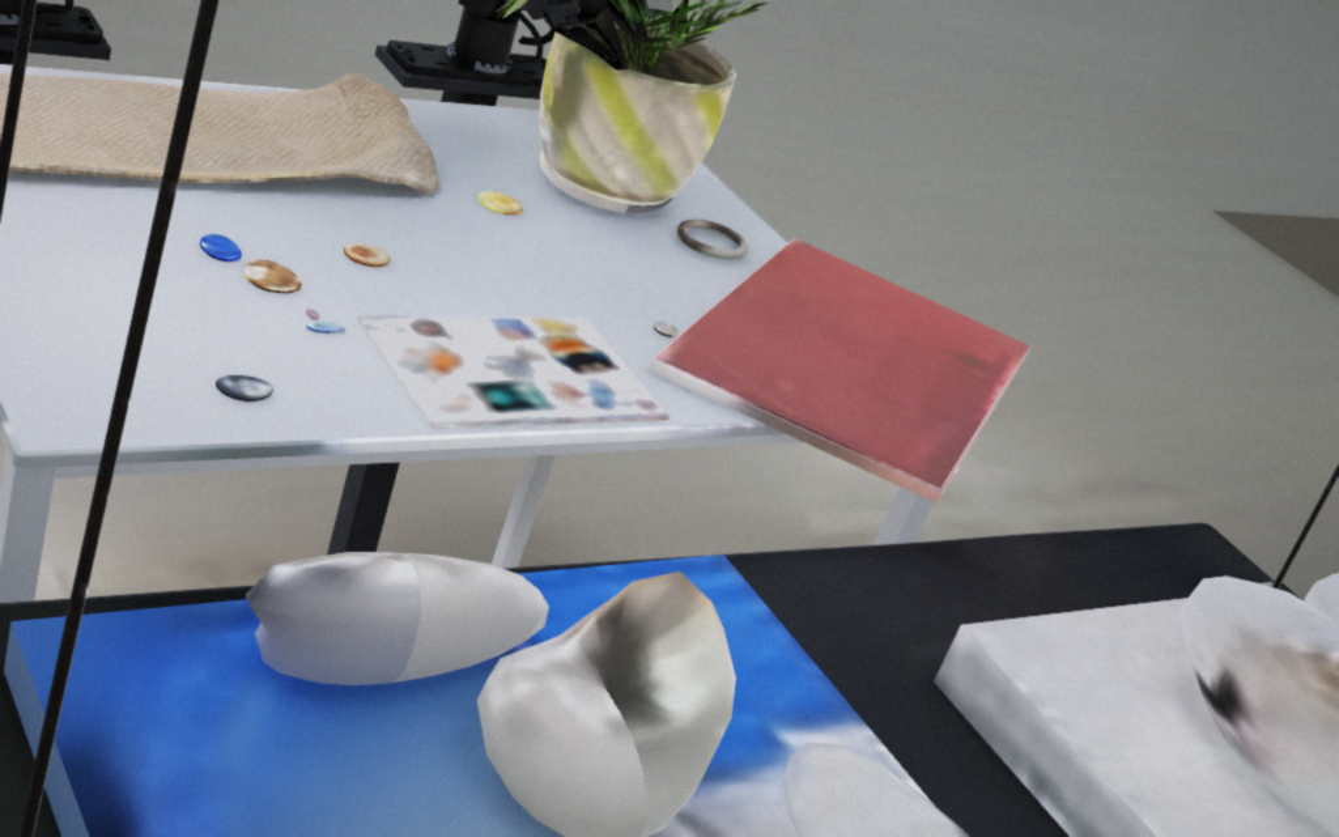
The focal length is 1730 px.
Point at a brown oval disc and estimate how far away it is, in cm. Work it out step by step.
Pixel: (267, 271)
Edge pixels: (243, 269), (301, 284)
Apparent size = sqrt((301 - 243)^2 + (284 - 269)^2) = 60 px
Real size: about 4.7 cm
Depth = focal length * real size / apparent size = 1730 * 4.7 / 60 = 135.5 cm
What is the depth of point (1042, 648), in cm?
121.4
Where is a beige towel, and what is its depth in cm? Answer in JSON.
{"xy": [358, 137], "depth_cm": 162.3}
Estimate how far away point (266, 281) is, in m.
1.368
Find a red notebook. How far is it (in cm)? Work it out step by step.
Pixel: (854, 386)
Edge pixels: (718, 302), (984, 425)
Apparent size = sqrt((984 - 718)^2 + (425 - 302)^2) = 293 px
Real size: about 26.2 cm
Depth = focal length * real size / apparent size = 1730 * 26.2 / 293 = 154.7 cm
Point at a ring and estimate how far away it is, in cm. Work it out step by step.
Pixel: (697, 224)
Edge pixels: (676, 227), (747, 251)
Apparent size = sqrt((747 - 676)^2 + (251 - 227)^2) = 75 px
Real size: about 7.4 cm
Depth = focal length * real size / apparent size = 1730 * 7.4 / 75 = 170.7 cm
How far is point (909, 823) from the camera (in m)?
1.018
